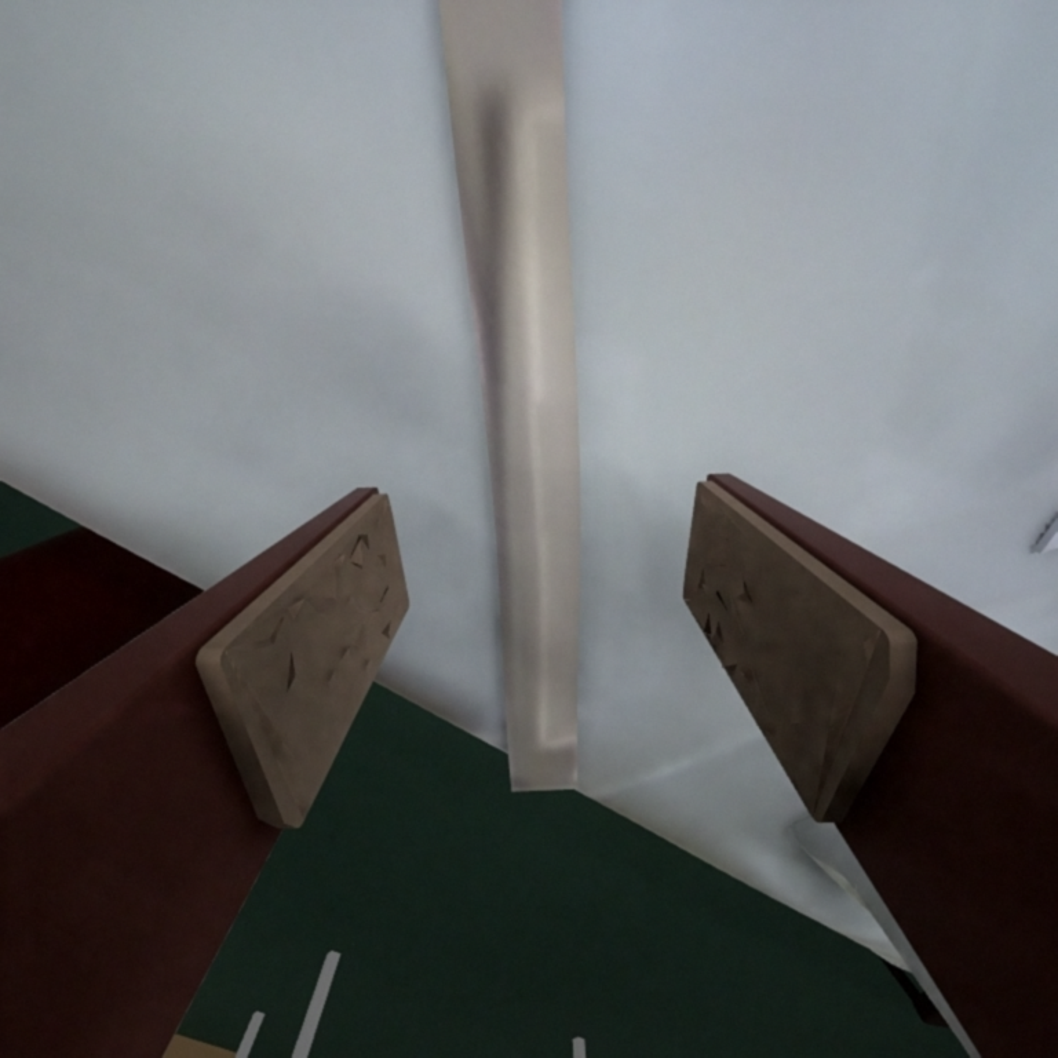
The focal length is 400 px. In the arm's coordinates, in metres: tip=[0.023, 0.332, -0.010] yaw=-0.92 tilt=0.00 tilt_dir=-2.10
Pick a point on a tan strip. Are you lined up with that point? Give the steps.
Tan strip: pixel (518, 274)
Where the gripper would land: (540, 485)
Offset right in the picture ~ -0.003 m
Offset up in the picture ~ 0.045 m
Picture right, in the arm's axes = (cos(yaw), sin(yaw)) = (cos(-0.92), sin(-0.92)) = (0.606, -0.796)
Picture up, in the arm's axes = (-sin(yaw), cos(yaw)) = (0.796, 0.606)
Move = offset right * picture right + offset up * picture up = -0.003 * (0.606, -0.796) + 0.045 * (0.796, 0.606) = (0.034, 0.030) m
New position = tip + move = (0.023, 0.332) + (0.034, 0.030) = (0.057, 0.362) m
Distance to move = sqrt(0.034**2 + 0.030**2) = 0.045 m
Lined up (within 0.02 m)? 0.045 >= 0.02, so no
